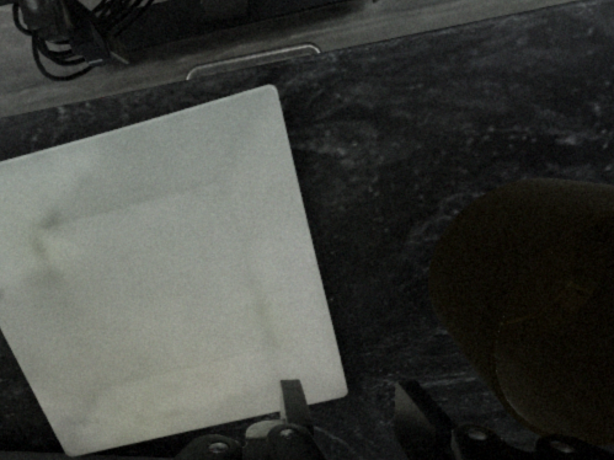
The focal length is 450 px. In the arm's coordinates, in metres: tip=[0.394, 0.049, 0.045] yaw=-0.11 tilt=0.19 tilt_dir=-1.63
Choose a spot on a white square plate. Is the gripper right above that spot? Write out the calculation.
White square plate: pixel (208, 265)
Spot straight below the gripper: (313, 301)
Gap right in the image ≈ -0.059 m
Gap up in the image ≈ 0.020 m
Image right, in the arm's axes = (cos(yaw), sin(yaw)) = (cos(-0.11), sin(-0.11)) = (0.994, -0.110)
Image up, in the arm's axes = (-sin(yaw), cos(yaw)) = (0.110, 0.994)
Move = gap right × image right + gap up × image up = -0.059 × (0.994, -0.110) + 0.020 × (0.110, 0.994) = (-0.056, 0.026) m
Goal = tip + move = (0.394, 0.049) + (-0.056, 0.026) = (0.338, 0.075) m
Distance to move = √((-0.056)² + 0.026²) = 0.062 m
Lined up (within 0.02 m)? 0.062 ≥ 0.02, so no
